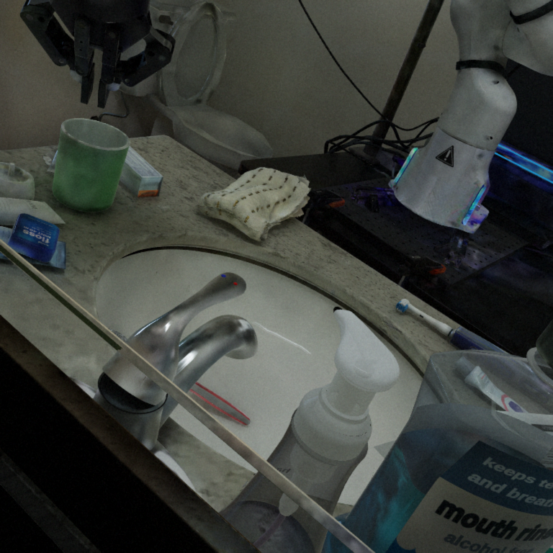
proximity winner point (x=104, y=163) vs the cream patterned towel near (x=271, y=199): point (x=104, y=163)
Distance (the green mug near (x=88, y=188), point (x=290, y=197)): 29.2 cm
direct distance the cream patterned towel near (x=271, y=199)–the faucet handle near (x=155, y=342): 46.2 cm
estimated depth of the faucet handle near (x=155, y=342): 41.4 cm
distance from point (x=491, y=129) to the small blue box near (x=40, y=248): 74.6 cm
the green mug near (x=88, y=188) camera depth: 70.3 cm
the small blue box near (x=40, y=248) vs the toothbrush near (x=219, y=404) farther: the toothbrush
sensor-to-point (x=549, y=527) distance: 34.6 cm
